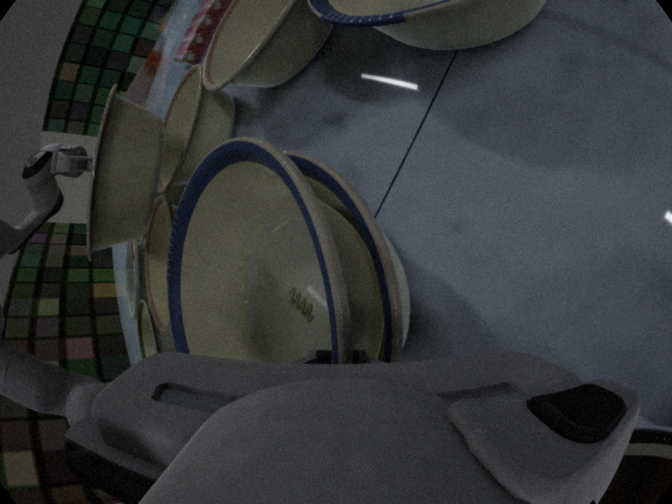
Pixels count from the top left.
**Answer this for the image: the pink rimmed cream basin at (x=113, y=174) closer to the camera than the spot at pixel (x=171, y=174)?**
Yes.

**The red bulk pack at (x=207, y=13) is how far from the camera in centimeters?**
About 80.5 cm.

**Report the depth value at the spot at pixel (x=573, y=213). Answer in centimeters.**
About 20.1 cm.

**Need depth of the spot at pixel (x=90, y=417) from the camera. Answer in centimeters.**
About 6.8 cm.

**How far is the spot at pixel (x=171, y=174) located from the pink rimmed cream basin at (x=113, y=174) in centimeters?**
About 42.3 cm.

